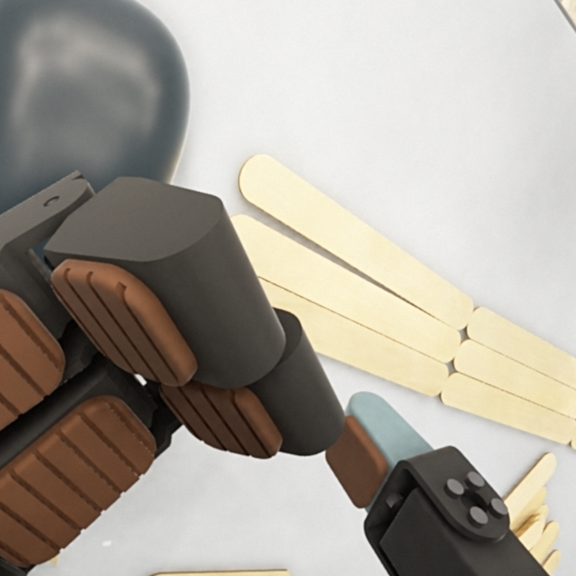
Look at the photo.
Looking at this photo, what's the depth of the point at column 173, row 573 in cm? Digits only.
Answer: 19.8
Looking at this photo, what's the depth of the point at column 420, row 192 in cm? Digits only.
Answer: 22.3
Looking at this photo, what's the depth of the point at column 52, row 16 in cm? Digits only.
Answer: 10.2
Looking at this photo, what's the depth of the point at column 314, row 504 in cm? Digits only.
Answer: 23.5
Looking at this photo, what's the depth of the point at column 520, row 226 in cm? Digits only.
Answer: 27.0
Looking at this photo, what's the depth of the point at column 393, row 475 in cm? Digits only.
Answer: 13.1
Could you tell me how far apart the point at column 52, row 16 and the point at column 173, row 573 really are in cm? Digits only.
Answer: 19.4
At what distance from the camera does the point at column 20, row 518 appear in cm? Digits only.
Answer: 7.1
